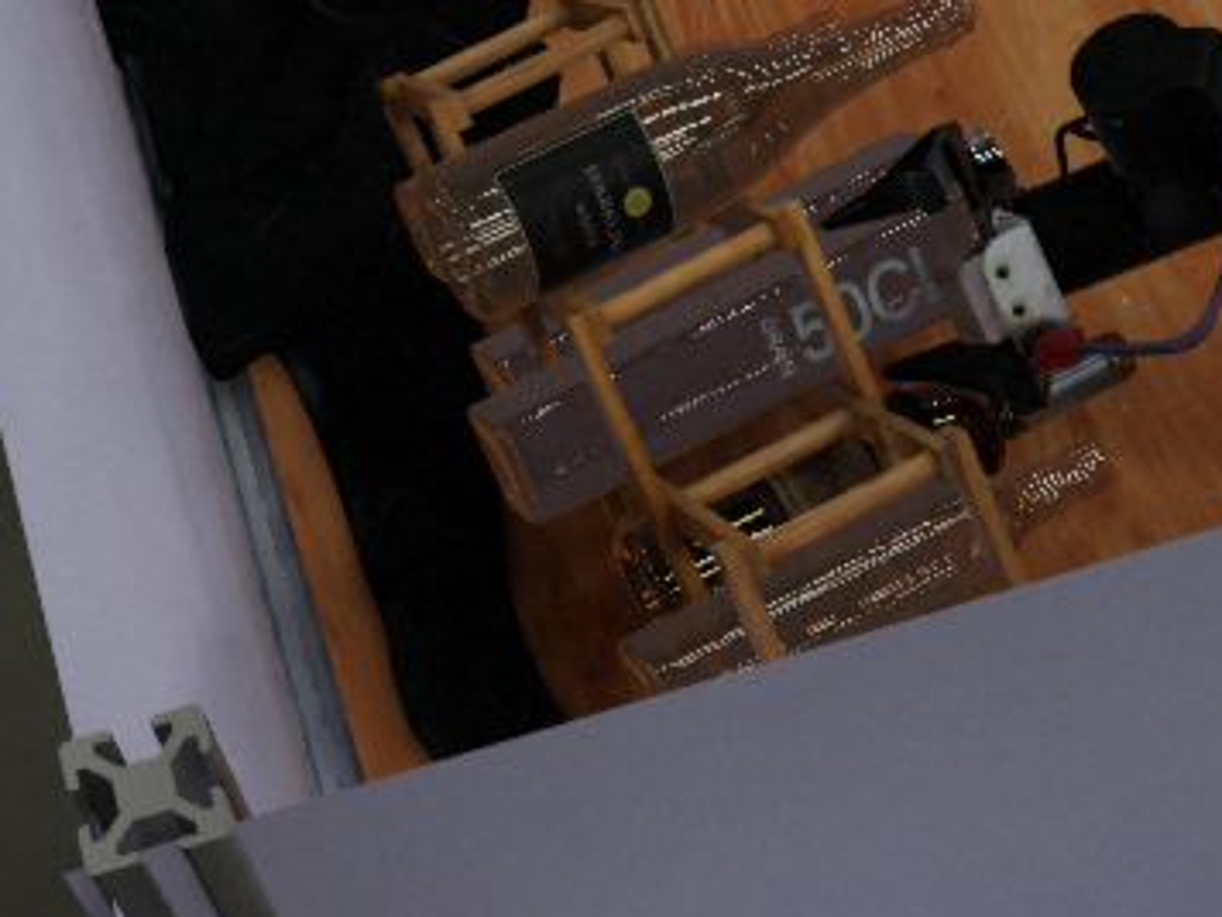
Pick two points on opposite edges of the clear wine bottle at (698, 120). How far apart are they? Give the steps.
Physical span ≈ 7.7 cm
Endpoints: (669, 58), (735, 198)
Span in pixels = √((735 - 669)² + (198 - 58)²) = 155 px
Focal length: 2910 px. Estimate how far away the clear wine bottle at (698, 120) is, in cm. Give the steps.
Depth = focal length × physical span / span in pixels = 2910 × 7.7 / 155 = 144.6 cm
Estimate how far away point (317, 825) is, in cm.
59.2
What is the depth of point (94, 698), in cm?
66.5
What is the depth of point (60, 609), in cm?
65.1
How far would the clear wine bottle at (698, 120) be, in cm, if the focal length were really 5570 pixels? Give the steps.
Depth = focal length × physical span / span in pixels = 5570 × 7.7 / 155 = 276.7 cm
